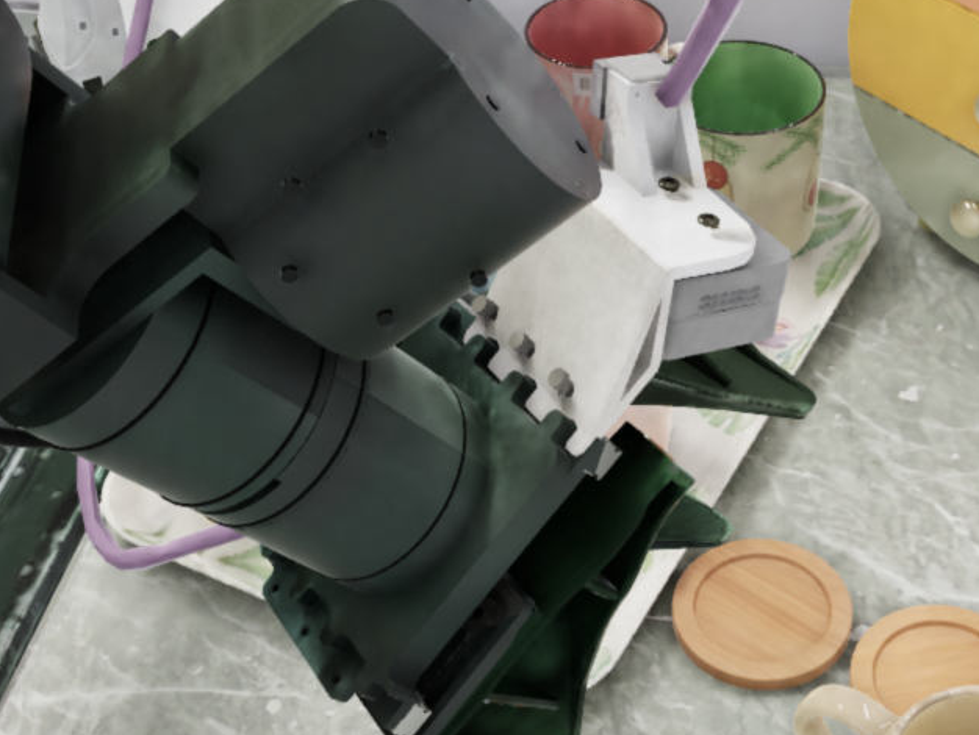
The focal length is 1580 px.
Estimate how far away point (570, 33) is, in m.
1.010
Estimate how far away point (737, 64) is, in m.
0.980
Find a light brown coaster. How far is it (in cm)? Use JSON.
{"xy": [760, 588], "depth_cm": 80.9}
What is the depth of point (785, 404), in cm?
59.3
